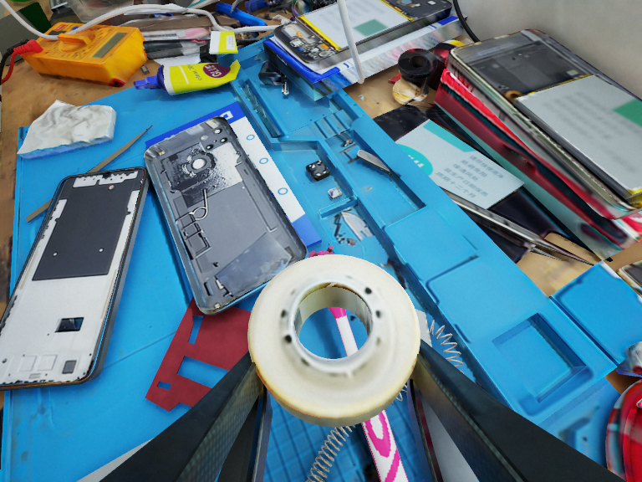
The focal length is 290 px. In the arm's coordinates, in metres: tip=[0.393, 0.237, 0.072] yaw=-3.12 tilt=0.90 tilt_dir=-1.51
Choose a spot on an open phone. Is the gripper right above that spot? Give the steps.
Open phone: at (547, 80)
Spot straight below the gripper: (342, 370)
Gap right in the image ≈ 0.160 m
Gap up in the image ≈ 0.177 m
Image right, in the arm's axes = (cos(yaw), sin(yaw)) = (cos(-3.12), sin(-3.12)) = (-1.000, -0.022)
Image up, in the arm's axes = (-sin(yaw), cos(yaw)) = (0.022, -1.000)
Move = gap right · image right + gap up · image up = 0.160 · (-1.000, -0.022) + 0.177 · (0.022, -1.000) = (-0.156, -0.181) m
Goal = tip + move = (0.393, 0.237) + (-0.156, -0.181) = (0.237, 0.056) m
Length of the move = √((-0.156)² + (-0.181)²) = 0.239 m
Lined up (within 0.02 m)? 0.239 ≥ 0.02, so no
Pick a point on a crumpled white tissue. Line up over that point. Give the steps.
Crumpled white tissue: at (59, 129)
Spot straight below the gripper: (342, 370)
Gap right in the image ≈ -0.253 m
Gap up in the image ≈ 0.224 m
Image right, in the arm's axes = (cos(yaw), sin(yaw)) = (cos(-3.12), sin(-3.12)) = (-1.000, -0.022)
Image up, in the arm's axes = (-sin(yaw), cos(yaw)) = (0.022, -1.000)
Move = gap right · image right + gap up · image up = -0.253 · (-1.000, -0.022) + 0.224 · (0.022, -1.000) = (0.258, -0.218) m
Goal = tip + move = (0.393, 0.237) + (0.258, -0.218) = (0.651, 0.019) m
Length of the move = √(0.258² + (-0.218)²) = 0.338 m
Already lined up (within 0.02 m)? 0.338 ≥ 0.02, so no
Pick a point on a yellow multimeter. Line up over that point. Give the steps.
Yellow multimeter: at (100, 59)
Spot straight below the gripper: (342, 370)
Gap right in the image ≈ -0.228 m
Gap up in the image ≈ 0.307 m
Image right, in the arm's axes = (cos(yaw), sin(yaw)) = (cos(-3.12), sin(-3.12)) = (-1.000, -0.022)
Image up, in the arm's axes = (-sin(yaw), cos(yaw)) = (0.022, -1.000)
Move = gap right · image right + gap up · image up = -0.228 · (-1.000, -0.022) + 0.307 · (0.022, -1.000) = (0.235, -0.302) m
Goal = tip + move = (0.393, 0.237) + (0.235, -0.302) = (0.628, -0.065) m
Length of the move = √(0.235² + (-0.302)²) = 0.383 m
Already lined up (within 0.02 m)? 0.383 ≥ 0.02, so no
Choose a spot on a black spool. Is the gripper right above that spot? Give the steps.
Black spool: at (420, 63)
Spot straight below the gripper: (342, 370)
Gap right in the image ≈ 0.085 m
Gap up in the image ≈ 0.232 m
Image right, in the arm's axes = (cos(yaw), sin(yaw)) = (cos(-3.12), sin(-3.12)) = (-1.000, -0.022)
Image up, in the arm's axes = (-sin(yaw), cos(yaw)) = (0.022, -1.000)
Move = gap right · image right + gap up · image up = 0.085 · (-1.000, -0.022) + 0.232 · (0.022, -1.000) = (-0.080, -0.234) m
Goal = tip + move = (0.393, 0.237) + (-0.080, -0.234) = (0.313, 0.003) m
Length of the move = √((-0.080)² + (-0.234)²) = 0.247 m
Lined up (within 0.02 m)? 0.247 ≥ 0.02, so no
